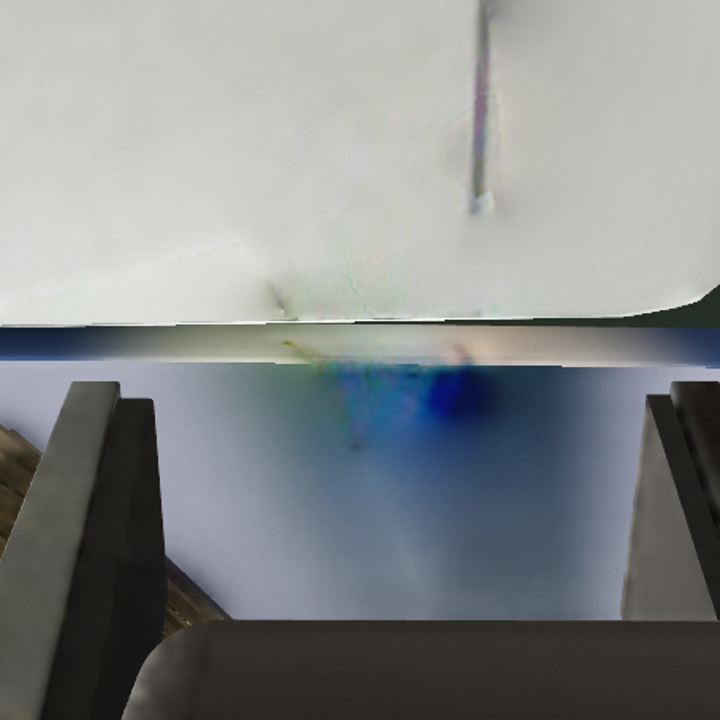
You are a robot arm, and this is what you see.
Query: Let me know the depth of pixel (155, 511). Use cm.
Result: About 13.1 centimetres
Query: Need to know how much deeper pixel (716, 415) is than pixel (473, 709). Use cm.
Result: About 8.1 centimetres
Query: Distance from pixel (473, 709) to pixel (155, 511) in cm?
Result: About 8.9 centimetres
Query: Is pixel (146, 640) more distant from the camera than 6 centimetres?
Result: Yep
